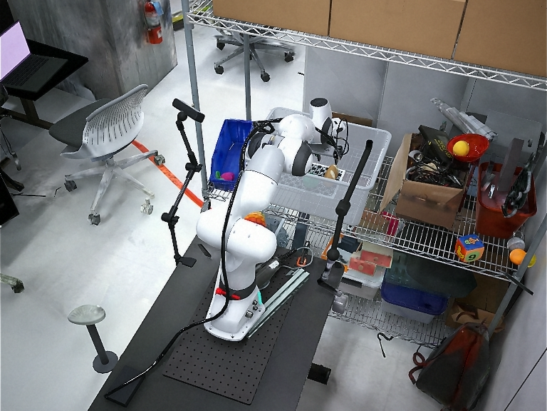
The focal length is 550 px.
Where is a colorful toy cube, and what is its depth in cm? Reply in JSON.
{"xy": [468, 253], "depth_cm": 210.7}
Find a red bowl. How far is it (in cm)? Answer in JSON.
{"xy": [478, 145], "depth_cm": 219.2}
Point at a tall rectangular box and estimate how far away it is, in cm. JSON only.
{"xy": [508, 166], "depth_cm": 210.5}
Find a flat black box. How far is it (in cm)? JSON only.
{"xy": [438, 144], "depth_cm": 222.3}
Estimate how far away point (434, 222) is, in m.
2.191
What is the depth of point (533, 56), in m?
1.543
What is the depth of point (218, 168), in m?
2.465
